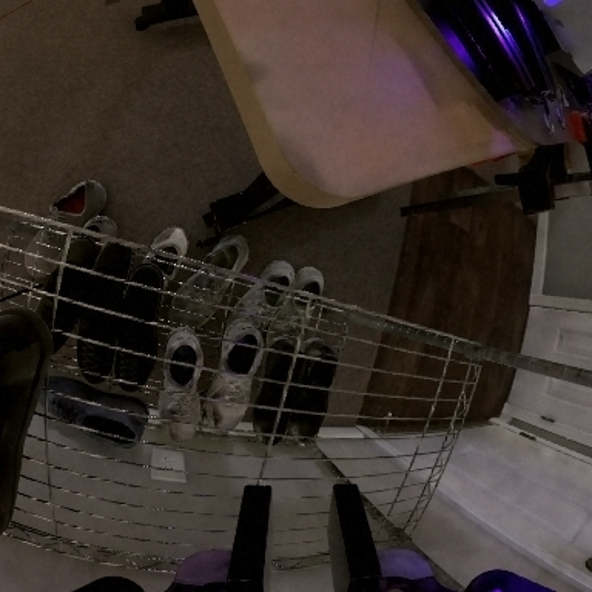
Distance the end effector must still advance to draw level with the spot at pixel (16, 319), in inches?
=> about 4 in
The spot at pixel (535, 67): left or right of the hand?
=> right
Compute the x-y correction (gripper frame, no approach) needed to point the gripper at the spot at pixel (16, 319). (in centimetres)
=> left: 22 cm, then up: 4 cm
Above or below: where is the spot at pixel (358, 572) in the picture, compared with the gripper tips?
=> below
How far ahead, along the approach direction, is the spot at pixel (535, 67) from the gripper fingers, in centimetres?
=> about 6 cm
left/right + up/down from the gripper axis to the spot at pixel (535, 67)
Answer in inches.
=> right: 7 in, then up: 9 in
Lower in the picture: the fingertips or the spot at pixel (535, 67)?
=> the fingertips
